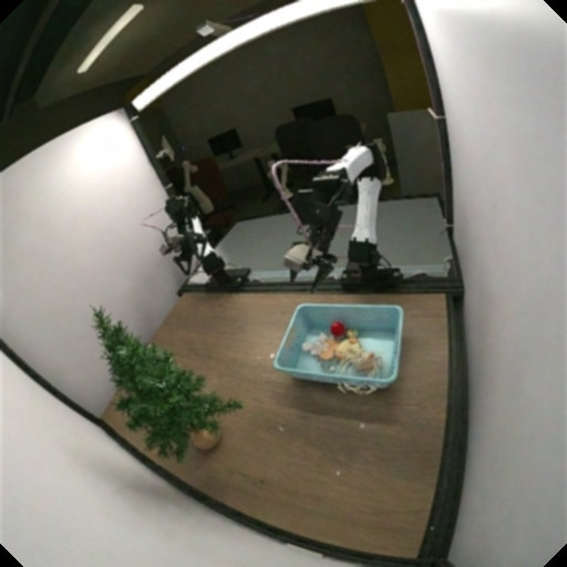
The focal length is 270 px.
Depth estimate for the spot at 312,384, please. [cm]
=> The range from the camera to the spot at 312,384 is 65.3 cm.
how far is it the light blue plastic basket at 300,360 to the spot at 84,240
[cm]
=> A straight line from the light blue plastic basket at 300,360 to the spot at 84,240 would be 92.1 cm long.
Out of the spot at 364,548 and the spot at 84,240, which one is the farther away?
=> Between the spot at 364,548 and the spot at 84,240, the object deeper in the scene is the spot at 84,240.
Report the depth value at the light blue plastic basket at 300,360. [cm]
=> Measured from the camera, the light blue plastic basket at 300,360 is 72.2 cm away.
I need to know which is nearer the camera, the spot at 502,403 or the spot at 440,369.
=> Comparing how far the spot at 502,403 and the spot at 440,369 are from the camera, the nearer is the spot at 502,403.
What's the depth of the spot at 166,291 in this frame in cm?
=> The depth of the spot at 166,291 is 121.0 cm.
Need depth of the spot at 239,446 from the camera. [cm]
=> The z-distance from the camera to the spot at 239,446 is 57.7 cm.
